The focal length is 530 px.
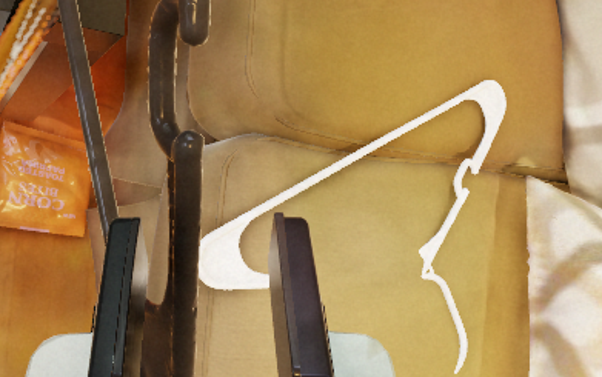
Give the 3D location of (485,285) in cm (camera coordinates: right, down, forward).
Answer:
(18.9, 9.8, 62.0)

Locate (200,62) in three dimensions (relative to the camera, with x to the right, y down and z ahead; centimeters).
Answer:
(-9.6, -12.1, 48.7)

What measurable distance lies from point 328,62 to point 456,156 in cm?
20.4

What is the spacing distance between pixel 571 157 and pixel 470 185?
15.8cm

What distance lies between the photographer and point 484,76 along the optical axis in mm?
612

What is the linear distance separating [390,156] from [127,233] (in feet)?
1.495

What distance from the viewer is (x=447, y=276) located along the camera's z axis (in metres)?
0.568

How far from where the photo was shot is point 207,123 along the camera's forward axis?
0.509m

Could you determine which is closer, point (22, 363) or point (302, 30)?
point (302, 30)

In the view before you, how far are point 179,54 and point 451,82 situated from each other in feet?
1.011

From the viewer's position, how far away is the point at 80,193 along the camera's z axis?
75.0 cm

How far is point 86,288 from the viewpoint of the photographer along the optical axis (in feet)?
2.548

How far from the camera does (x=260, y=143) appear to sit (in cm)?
45.1

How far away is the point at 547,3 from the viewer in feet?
2.304

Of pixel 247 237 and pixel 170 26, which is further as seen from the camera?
pixel 247 237

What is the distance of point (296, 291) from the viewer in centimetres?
10.9

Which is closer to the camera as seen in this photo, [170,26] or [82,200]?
[170,26]
